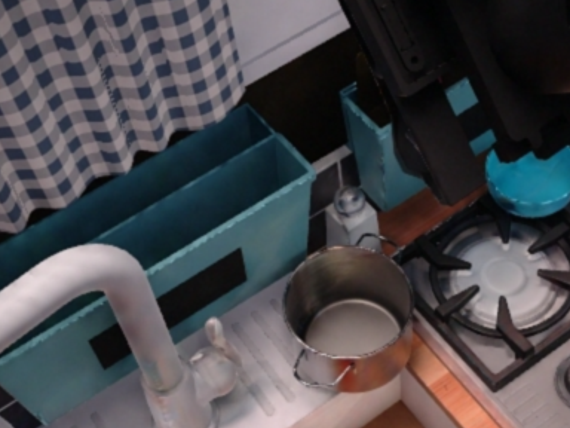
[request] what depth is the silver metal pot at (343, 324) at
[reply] Roughly 74.2 centimeters.
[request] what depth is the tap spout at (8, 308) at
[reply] Roughly 50.1 centimeters.
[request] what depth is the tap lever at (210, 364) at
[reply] Roughly 67.4 centimeters.
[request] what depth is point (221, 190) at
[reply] Roughly 65.8 centimeters.
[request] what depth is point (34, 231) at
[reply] Roughly 63.3 centimeters.
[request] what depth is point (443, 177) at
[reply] Roughly 39.6 centimeters.
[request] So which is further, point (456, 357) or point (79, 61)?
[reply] Point (456, 357) is further.
